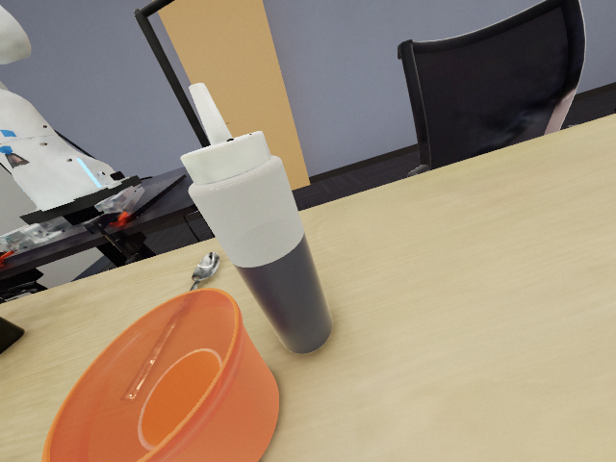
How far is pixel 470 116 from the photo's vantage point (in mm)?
558

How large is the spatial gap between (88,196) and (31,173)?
0.097 m

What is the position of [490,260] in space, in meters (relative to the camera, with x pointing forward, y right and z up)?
(0.178, 0.169, -0.027)

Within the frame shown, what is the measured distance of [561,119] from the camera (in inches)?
20.73

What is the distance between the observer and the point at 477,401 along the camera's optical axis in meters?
0.107

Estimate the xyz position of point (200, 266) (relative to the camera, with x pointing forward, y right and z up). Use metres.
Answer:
(0.282, -0.156, -0.051)

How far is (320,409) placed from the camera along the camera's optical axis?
0.399 ft

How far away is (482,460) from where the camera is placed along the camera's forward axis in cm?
9.1

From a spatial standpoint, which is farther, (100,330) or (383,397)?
(100,330)

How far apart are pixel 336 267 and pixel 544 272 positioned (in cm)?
17.2

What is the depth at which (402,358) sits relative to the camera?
0.133 m

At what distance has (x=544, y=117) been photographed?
0.543 m

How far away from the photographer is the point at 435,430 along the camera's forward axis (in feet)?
0.337

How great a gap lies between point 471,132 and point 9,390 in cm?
98.8

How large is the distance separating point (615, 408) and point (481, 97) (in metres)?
0.726

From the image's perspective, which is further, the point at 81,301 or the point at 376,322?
the point at 81,301

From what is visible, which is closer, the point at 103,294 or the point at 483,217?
the point at 483,217
